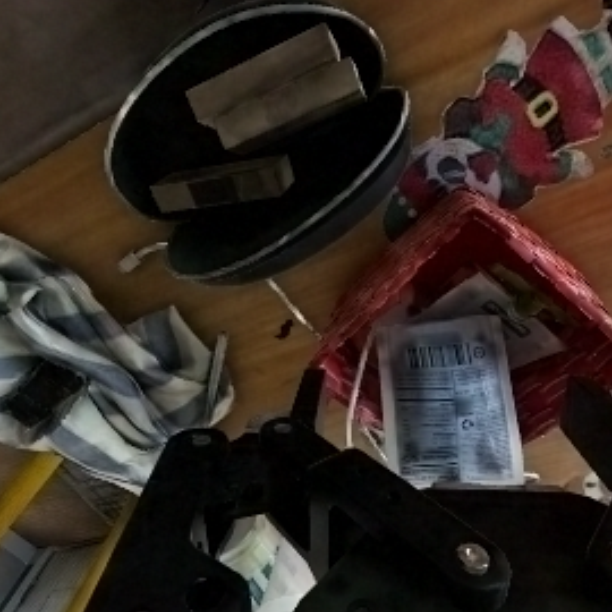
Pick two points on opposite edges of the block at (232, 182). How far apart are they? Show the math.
True span ≈ 7.9 cm
Edge pixels: (154, 196), (292, 173)
Apparent span = √((292 − 154)² + (196 − 173)²) = 140 px
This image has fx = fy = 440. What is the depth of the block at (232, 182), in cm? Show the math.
Distance = focal length × true span / apparent span = 440 × 7.9 / 140 = 24.8 cm
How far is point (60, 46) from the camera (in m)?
1.025
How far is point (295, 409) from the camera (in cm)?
12.6
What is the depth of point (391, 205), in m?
0.275
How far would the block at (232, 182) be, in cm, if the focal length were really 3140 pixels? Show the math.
Distance = focal length × true span / apparent span = 3140 × 7.9 / 140 = 177.2 cm
